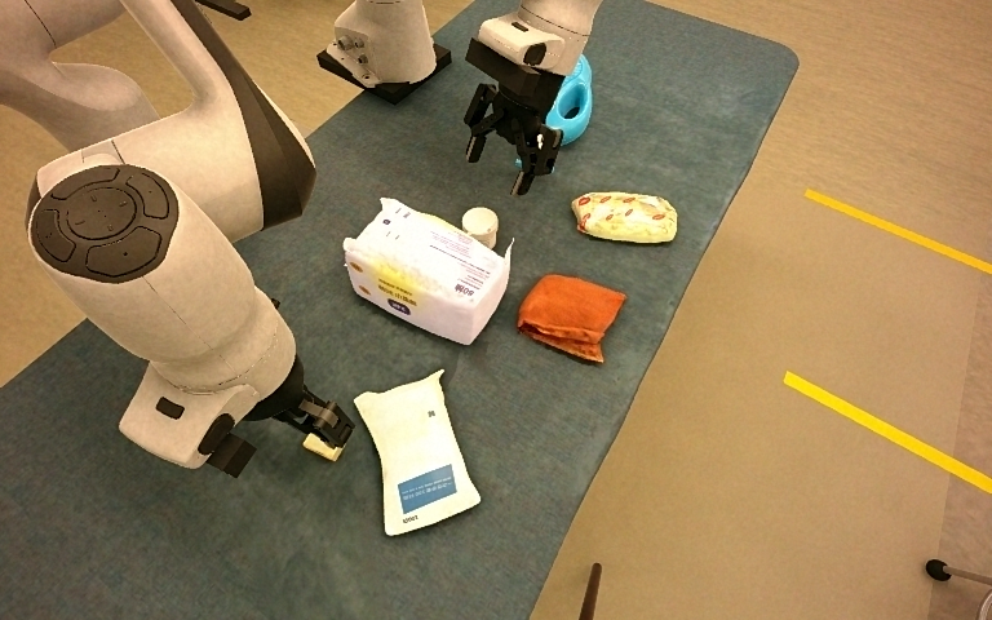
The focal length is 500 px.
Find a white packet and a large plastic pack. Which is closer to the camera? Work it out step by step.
White packet: pixel (430, 486), depth ≈ 56.1 cm
Large plastic pack: pixel (446, 277), depth ≈ 62.1 cm
Comparison: 56.1 < 62.1
Closer to the camera: white packet
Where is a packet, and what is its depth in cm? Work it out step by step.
Location: (625, 209)
Opposite edges: (575, 212), (676, 222)
Span in the image = √((676 − 575)² + (222 − 212)²) = 101 px
Physical span ≈ 15.5 cm
Depth = focal length × physical span / span in the image = 500 × 15.5 / 101 = 76.7 cm
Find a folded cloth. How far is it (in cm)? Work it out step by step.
Location: (553, 317)
Opposite edges: (525, 299), (608, 327)
Span in the image = √((608 − 525)² + (327 − 299)²) = 88 px
Physical span ≈ 11.7 cm
Depth = focal length × physical span / span in the image = 500 × 11.7 / 88 = 66.5 cm
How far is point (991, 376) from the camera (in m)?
1.47
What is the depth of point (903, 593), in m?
1.18
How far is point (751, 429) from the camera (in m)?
1.39
